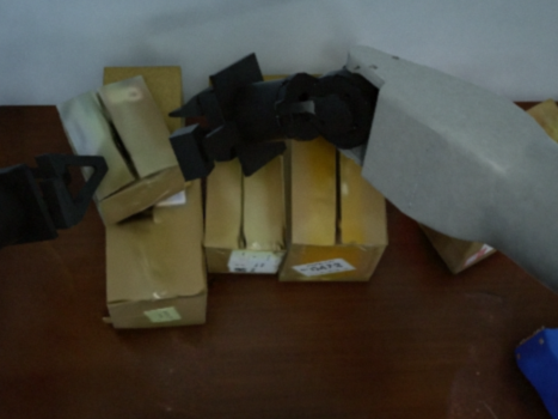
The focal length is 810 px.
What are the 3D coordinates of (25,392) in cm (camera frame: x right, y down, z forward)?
(-26.1, 18.8, 85.1)

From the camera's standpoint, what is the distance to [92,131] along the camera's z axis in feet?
2.612

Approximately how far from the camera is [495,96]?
2.101 feet

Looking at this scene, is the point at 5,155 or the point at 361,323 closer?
the point at 361,323

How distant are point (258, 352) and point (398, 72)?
1.208 ft

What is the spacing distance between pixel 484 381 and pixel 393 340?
10.6 centimetres

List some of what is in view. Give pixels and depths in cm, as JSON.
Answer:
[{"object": "brown box", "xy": [157, 246], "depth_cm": 82.3}, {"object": "blue tape dispenser", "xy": [556, 370], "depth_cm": 82.5}]

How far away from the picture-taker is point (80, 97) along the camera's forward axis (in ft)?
2.658

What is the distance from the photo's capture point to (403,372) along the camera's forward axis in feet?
2.884

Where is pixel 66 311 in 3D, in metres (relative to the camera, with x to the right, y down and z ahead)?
(-0.229, 0.110, 0.886)

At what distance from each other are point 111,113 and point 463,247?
39.0 cm

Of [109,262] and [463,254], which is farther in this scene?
[463,254]

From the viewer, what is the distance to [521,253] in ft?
1.911

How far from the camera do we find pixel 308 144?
32.91 inches

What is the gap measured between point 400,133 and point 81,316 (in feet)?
1.437

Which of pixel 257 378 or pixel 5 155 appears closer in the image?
pixel 257 378

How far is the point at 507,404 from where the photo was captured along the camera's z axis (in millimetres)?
872

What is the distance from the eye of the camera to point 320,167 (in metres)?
0.823
